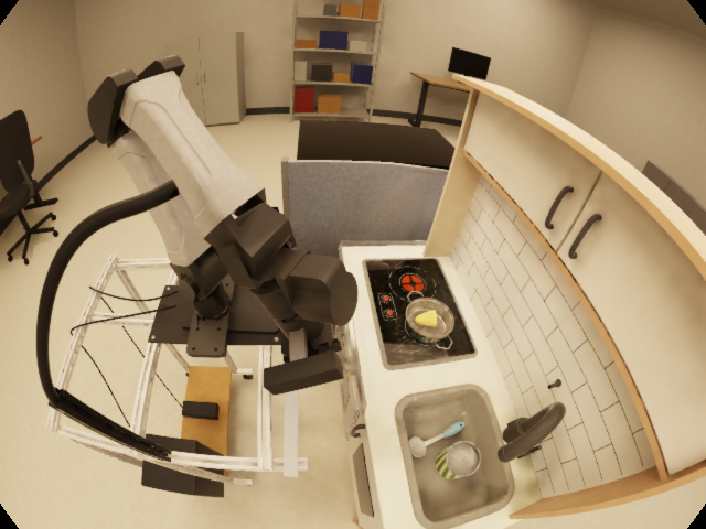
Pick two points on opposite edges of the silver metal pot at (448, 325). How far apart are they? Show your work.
Physical size ≈ 9.7 cm
Edge pixels: (405, 311), (452, 328)
Size in the image = √((452 − 405)² + (328 − 311)²) = 50 px
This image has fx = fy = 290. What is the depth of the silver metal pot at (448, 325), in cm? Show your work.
Depth = focal length × physical size ÷ size in the image = 290 × 9.7 ÷ 50 = 56.3 cm
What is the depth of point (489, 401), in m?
0.451
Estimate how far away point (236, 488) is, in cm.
77.9
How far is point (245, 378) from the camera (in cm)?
109.1
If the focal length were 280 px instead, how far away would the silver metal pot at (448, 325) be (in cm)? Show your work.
Depth = focal length × physical size ÷ size in the image = 280 × 9.7 ÷ 50 = 54.3 cm
